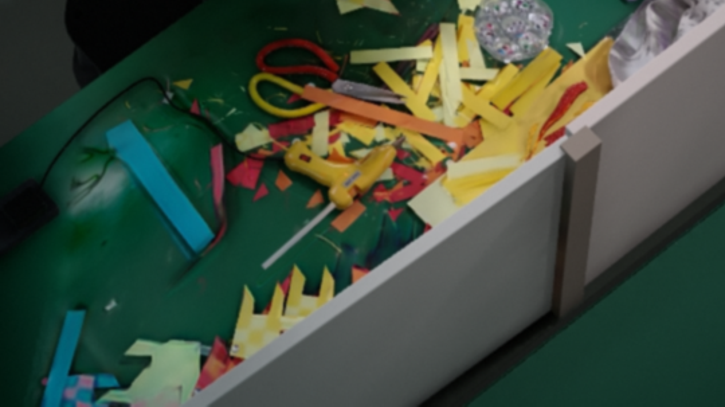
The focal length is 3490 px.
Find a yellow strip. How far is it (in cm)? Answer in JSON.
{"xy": [505, 94], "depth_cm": 445.3}
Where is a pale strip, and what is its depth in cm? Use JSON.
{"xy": [458, 168], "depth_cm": 440.1}
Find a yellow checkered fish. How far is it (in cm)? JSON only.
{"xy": [310, 304], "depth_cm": 430.6}
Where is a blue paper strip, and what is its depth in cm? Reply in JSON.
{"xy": [175, 203], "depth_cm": 437.8}
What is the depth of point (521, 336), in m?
4.273
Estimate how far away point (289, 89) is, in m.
4.452
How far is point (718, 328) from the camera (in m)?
4.313
